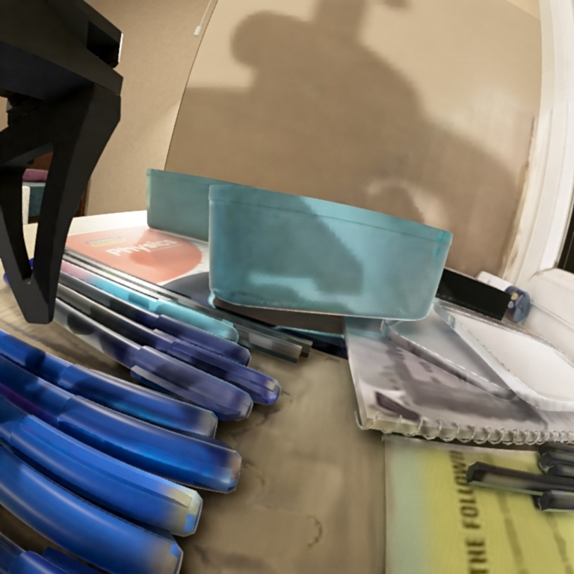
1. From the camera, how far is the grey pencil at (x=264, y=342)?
12.9 cm
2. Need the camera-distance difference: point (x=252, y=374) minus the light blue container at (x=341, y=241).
-4.4 cm
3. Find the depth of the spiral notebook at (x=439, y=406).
9.9 cm
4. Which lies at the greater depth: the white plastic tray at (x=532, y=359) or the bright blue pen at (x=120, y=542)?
the white plastic tray
